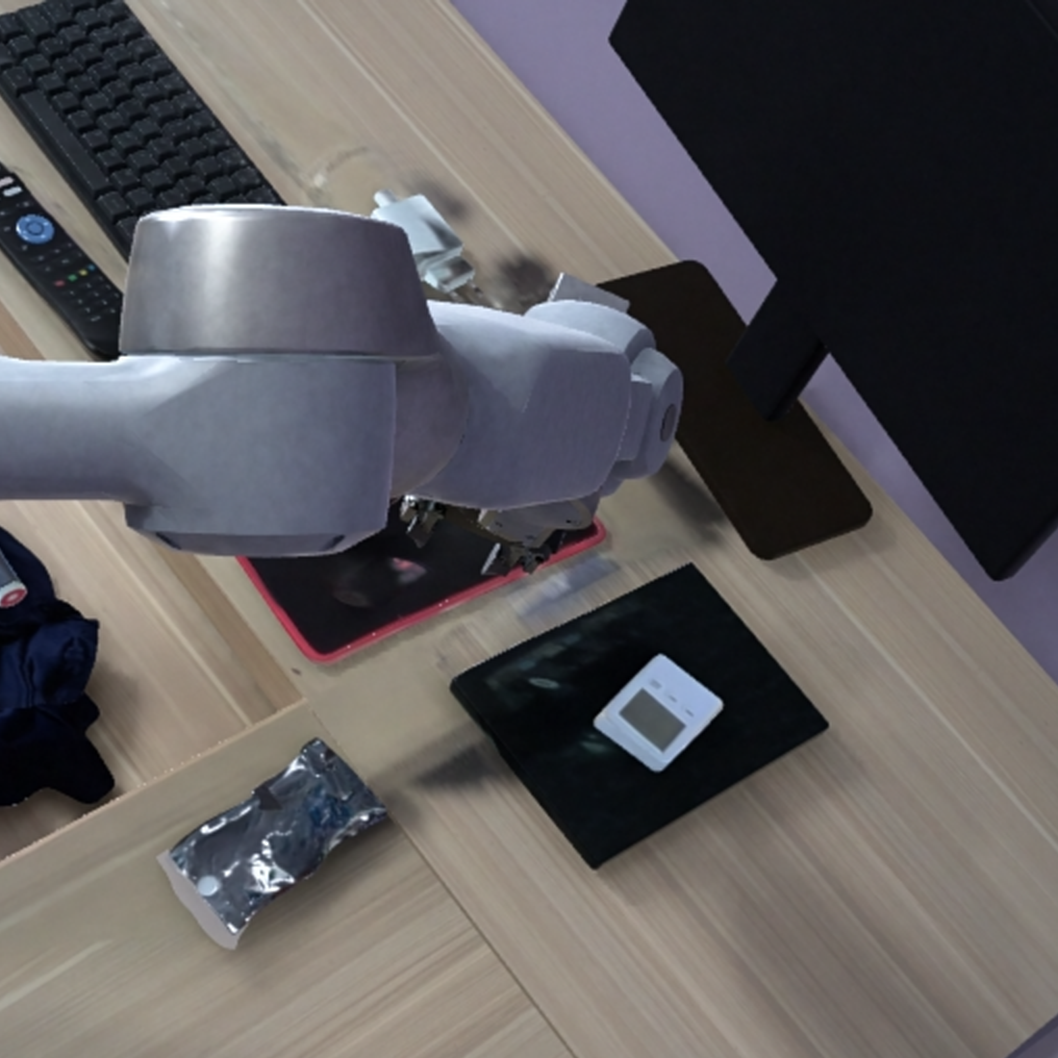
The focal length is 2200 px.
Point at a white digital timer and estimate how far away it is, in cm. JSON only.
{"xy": [644, 702], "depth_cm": 138.7}
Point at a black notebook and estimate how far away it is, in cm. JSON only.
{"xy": [761, 721], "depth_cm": 142.2}
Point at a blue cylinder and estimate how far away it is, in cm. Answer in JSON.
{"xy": [9, 582], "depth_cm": 137.3}
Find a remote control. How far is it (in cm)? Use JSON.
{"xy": [80, 296], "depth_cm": 143.1}
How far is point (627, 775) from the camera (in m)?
1.367
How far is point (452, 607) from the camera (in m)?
1.413
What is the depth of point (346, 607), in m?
1.387
